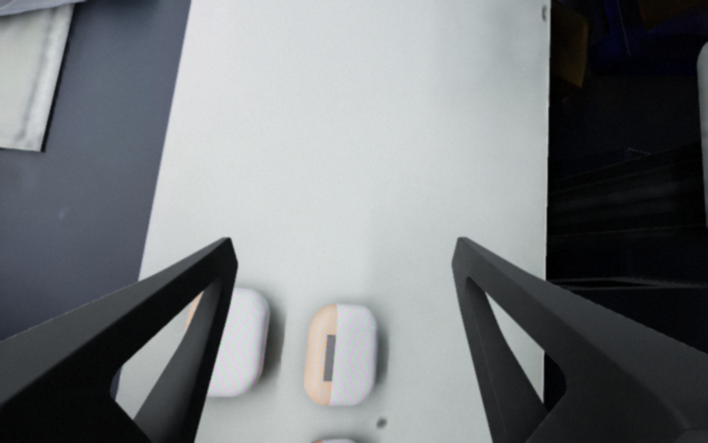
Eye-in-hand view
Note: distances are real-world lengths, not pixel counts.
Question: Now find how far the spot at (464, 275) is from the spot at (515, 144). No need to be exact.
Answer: Just about 8 inches.

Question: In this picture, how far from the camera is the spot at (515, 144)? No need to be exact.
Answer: Close to 11 inches.

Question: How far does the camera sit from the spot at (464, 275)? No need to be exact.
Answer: 4 inches or so.

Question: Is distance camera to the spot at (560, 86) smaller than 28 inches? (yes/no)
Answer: no

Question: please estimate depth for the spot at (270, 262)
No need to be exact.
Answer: The spot at (270, 262) sits about 8 inches away.

